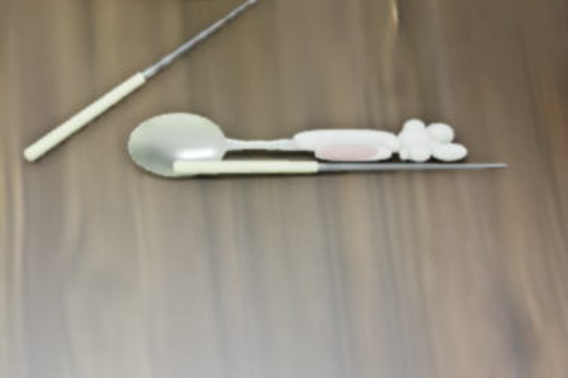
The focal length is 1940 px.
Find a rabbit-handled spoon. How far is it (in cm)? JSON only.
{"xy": [151, 148], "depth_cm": 106.9}
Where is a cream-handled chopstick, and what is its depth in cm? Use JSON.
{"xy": [217, 167], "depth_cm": 106.6}
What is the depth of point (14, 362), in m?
1.027
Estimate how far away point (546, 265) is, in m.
1.080
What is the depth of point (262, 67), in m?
1.101
